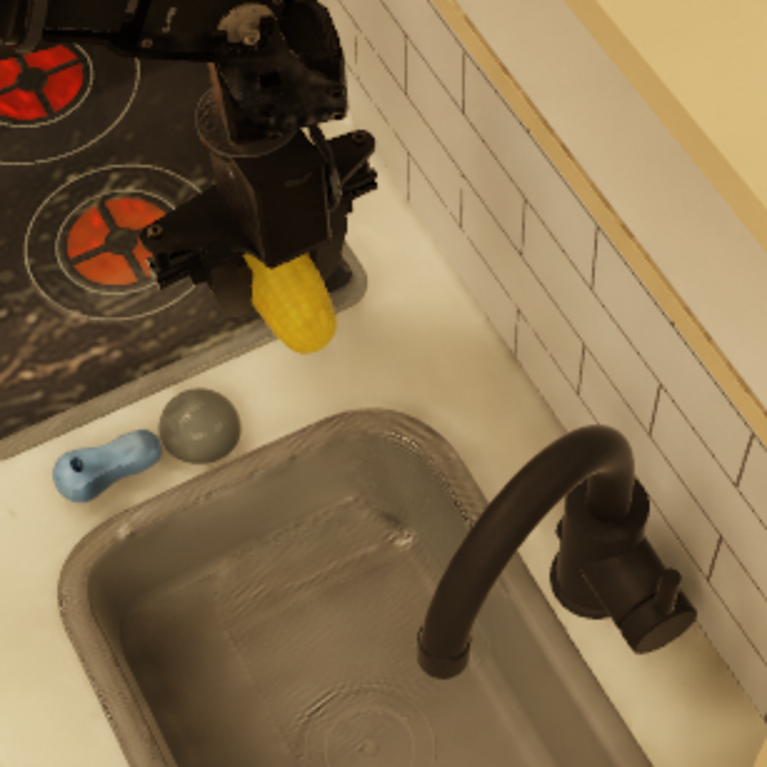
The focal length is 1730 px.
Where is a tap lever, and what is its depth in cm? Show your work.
Position in the image: (673, 623)
Opposite edges: (633, 651), (682, 592)
Size in pixels = sqrt((682 - 633)^2 + (651 - 592)^2) = 77 px
Actual size: about 2.9 cm
Distance from the camera = focal length * actual size / size in pixels = 1730 * 2.9 / 77 = 65.2 cm
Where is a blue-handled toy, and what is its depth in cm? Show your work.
Position in the image: (186, 425)
Opposite edges: (53, 472), (239, 413)
Size in pixels = sqrt((239 - 53)^2 + (472 - 413)^2) = 195 px
Actual size: about 8.3 cm
Distance from the camera = focal length * actual size / size in pixels = 1730 * 8.3 / 195 = 73.6 cm
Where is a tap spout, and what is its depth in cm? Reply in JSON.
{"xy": [463, 600], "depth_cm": 56.6}
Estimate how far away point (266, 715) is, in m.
0.751
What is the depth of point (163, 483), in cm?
73.8
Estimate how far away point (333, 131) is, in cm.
82.9
